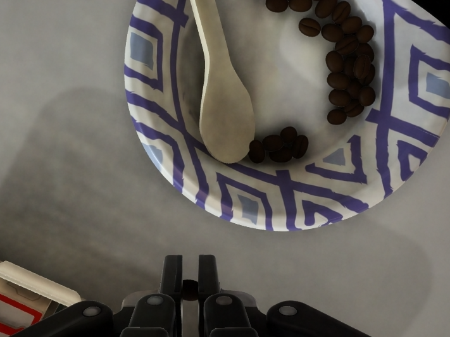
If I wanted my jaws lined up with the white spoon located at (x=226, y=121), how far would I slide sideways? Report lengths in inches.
Approximately 0.7 in to the right.
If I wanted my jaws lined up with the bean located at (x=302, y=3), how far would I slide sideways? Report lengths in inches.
Approximately 2.2 in to the right.
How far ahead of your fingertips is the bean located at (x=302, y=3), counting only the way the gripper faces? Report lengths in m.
Around 0.064 m forward.
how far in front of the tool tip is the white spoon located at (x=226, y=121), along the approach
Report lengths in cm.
6.5 cm from the fingertips.
